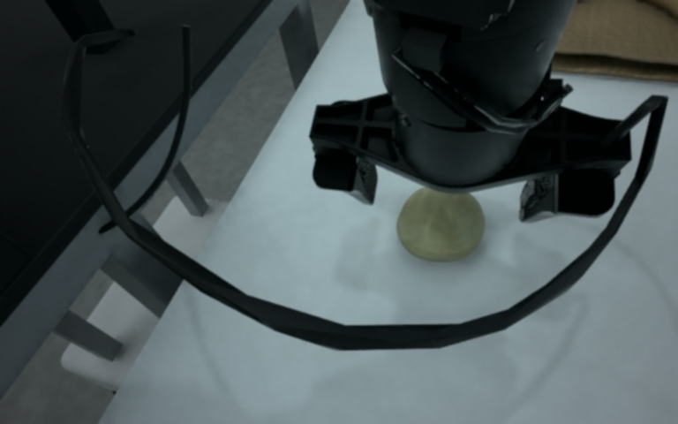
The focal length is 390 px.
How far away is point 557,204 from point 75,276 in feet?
0.962

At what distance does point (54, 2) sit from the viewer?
1.125 ft

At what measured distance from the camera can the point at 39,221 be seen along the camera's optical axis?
240mm

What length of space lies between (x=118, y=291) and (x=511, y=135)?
3.376 feet

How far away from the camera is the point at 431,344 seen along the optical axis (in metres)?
0.125

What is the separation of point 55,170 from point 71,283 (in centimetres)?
8.0

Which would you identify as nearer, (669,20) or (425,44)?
(425,44)

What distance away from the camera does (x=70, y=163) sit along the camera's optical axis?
27.3cm

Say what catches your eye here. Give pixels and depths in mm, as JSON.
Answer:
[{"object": "bun", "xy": [429, 236], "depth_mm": 260}]

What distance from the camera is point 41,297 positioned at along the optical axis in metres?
0.238

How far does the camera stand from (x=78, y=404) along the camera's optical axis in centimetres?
103.8

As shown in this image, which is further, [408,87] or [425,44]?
[408,87]

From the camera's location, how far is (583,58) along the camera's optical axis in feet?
1.299

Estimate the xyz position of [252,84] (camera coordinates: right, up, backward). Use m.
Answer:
(-0.432, 0.640, -1.938)

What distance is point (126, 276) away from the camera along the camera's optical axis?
312 mm

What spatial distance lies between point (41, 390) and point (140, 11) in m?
1.141

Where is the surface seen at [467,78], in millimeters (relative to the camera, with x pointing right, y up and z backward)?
(35, 37, -106)

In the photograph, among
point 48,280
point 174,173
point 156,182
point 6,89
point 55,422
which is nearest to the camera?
point 48,280
